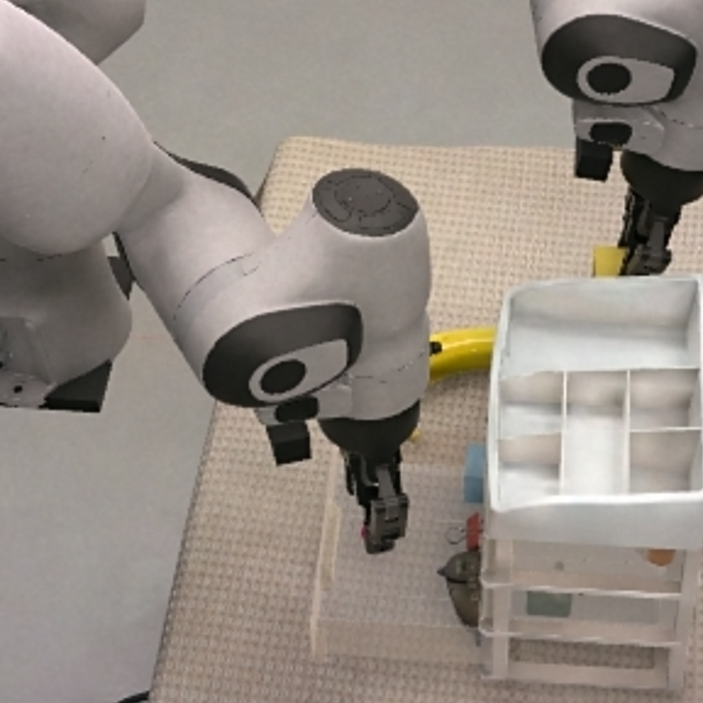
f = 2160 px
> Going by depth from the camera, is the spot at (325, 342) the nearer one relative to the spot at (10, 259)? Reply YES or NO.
YES.
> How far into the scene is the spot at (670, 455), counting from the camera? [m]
Its depth is about 1.55 metres.
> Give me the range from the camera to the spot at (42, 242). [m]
Its depth is about 1.23 metres.
